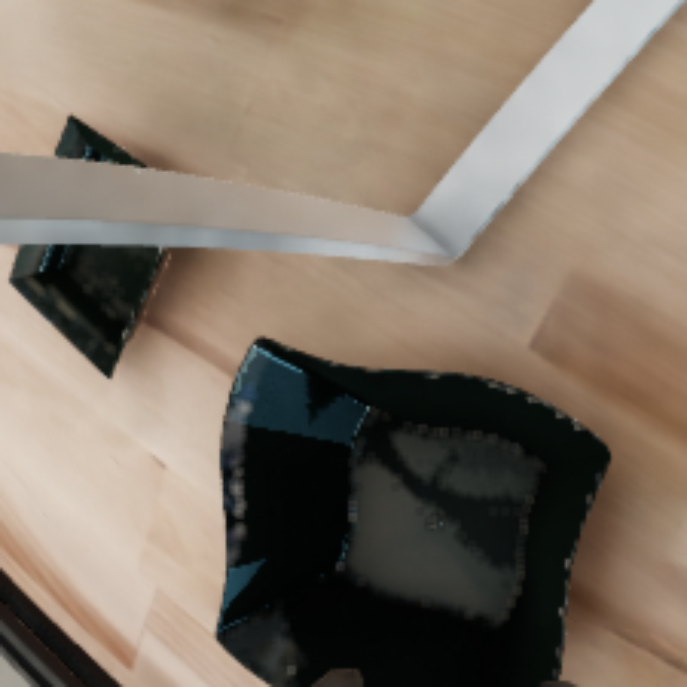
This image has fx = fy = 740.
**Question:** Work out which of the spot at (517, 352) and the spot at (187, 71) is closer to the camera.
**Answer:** spot at (517, 352)

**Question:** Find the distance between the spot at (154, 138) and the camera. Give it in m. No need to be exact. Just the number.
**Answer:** 0.23

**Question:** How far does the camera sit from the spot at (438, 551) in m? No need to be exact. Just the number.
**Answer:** 0.19

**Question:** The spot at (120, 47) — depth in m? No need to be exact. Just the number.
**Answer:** 0.23

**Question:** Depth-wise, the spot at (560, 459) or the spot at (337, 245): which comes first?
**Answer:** spot at (337, 245)

